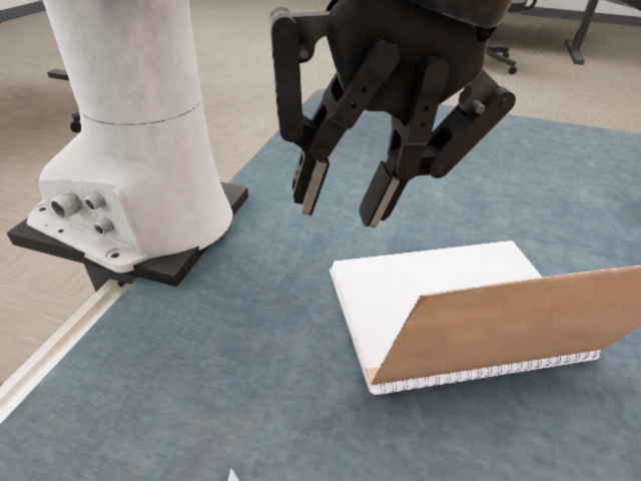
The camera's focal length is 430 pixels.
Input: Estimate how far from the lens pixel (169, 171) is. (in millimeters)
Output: 408
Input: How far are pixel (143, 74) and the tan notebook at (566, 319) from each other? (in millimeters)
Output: 364
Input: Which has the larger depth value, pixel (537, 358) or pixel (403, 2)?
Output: pixel (537, 358)
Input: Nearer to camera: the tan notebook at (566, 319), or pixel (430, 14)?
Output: pixel (430, 14)
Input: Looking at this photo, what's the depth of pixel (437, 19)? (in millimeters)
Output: 201
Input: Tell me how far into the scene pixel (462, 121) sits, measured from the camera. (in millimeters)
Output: 243
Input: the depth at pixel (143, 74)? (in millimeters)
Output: 350
